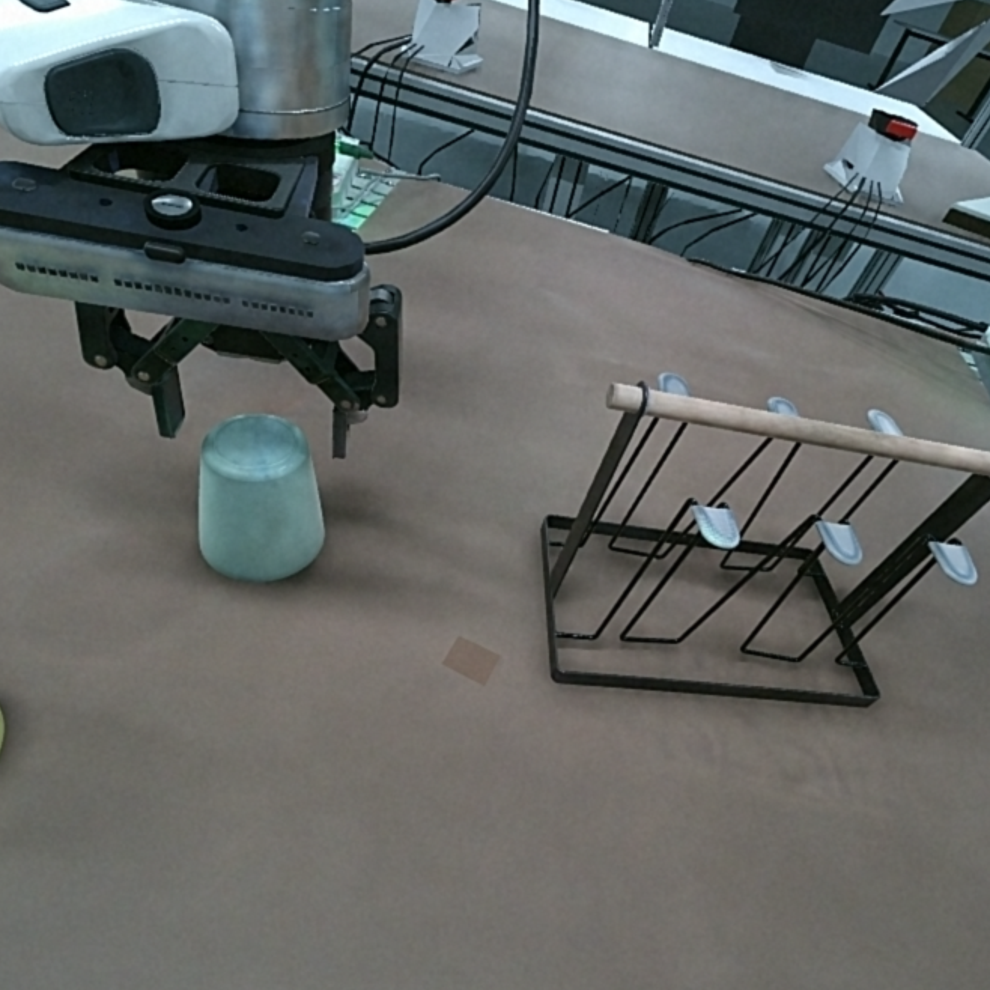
Tell me how long the mint green cup located at (262, 486) is, end to end.
A. 10.4cm B. 15.4cm
A
